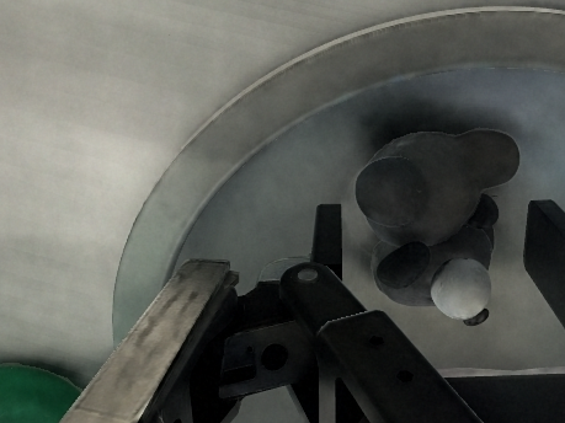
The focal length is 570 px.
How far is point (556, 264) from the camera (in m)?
0.145
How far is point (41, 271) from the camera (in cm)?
12.7
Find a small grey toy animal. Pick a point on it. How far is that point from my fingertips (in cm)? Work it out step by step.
Where the fingertips would meet: pixel (430, 225), depth ~ 17.0 cm
Small grey toy animal: pixel (437, 177), depth ~ 16.0 cm
Forward = object depth - fingertip depth = 16.0 - 17.0 = -1.0 cm
Right of the fingertips ~ 0.1 cm
Down from the fingertips ~ -1.5 cm
Distance = sqrt(forward**2 + right**2 + down**2) = sqrt((-1.0)**2 + 0.1**2 + (-1.5)**2) = 1.8 cm
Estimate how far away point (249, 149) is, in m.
0.114
